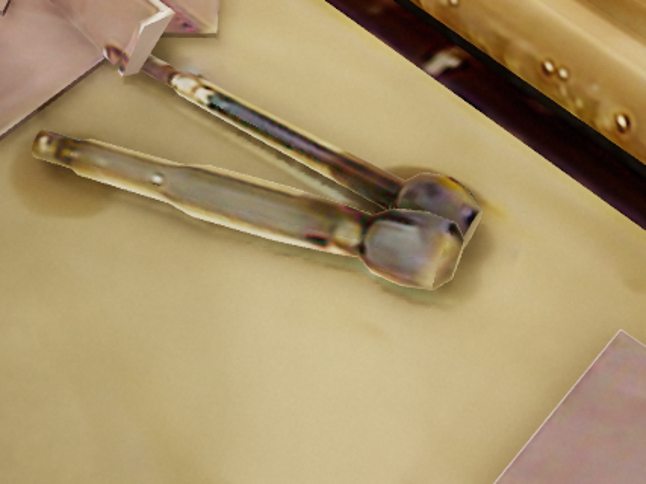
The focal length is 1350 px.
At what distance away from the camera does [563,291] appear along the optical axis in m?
0.47

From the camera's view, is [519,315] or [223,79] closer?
[519,315]

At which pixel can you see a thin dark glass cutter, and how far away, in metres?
(229,108), 0.489 metres

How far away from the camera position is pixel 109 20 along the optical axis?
496 mm

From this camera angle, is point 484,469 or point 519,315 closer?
point 484,469

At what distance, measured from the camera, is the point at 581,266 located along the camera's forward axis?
47.8 cm

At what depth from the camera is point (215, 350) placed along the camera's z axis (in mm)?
443

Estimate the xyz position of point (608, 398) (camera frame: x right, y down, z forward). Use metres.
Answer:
(0.090, 0.049, 0.425)

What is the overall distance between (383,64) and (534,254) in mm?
101

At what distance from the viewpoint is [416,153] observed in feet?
1.64

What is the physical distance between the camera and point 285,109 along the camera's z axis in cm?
50.7

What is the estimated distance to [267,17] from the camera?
0.53m

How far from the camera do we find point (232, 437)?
16.74 inches

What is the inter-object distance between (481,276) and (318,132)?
83 millimetres

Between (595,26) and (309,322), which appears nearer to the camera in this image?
(309,322)

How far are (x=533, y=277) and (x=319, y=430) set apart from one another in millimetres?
98

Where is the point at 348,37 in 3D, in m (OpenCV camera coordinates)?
(0.010, -0.081, 0.532)

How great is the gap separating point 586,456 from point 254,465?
4.01 inches
